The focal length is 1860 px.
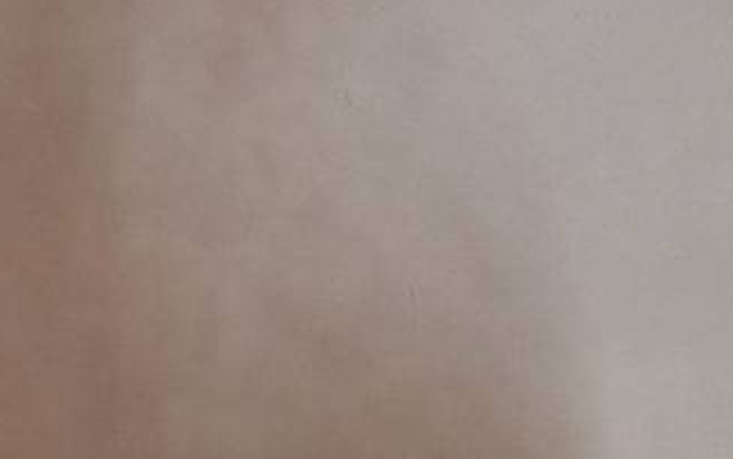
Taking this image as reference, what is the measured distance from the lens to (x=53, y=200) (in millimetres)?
130

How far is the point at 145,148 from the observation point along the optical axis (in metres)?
0.130

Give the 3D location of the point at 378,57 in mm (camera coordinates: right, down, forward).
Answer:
(1, -12, 130)

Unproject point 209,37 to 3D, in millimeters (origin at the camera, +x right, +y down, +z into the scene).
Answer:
(-11, -13, 129)

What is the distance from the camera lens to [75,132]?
0.425ft

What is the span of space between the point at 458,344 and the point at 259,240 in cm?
1.6

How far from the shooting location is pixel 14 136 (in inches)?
5.10

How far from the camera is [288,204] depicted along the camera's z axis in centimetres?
13.1

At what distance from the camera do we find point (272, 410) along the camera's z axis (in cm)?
13.3

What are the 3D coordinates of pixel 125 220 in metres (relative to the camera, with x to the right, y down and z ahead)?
(-0.017, -0.001, 0.131)

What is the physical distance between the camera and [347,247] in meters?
0.132

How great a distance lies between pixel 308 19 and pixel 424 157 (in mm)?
13

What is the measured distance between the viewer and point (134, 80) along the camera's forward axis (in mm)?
129

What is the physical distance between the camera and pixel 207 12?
5.07 inches
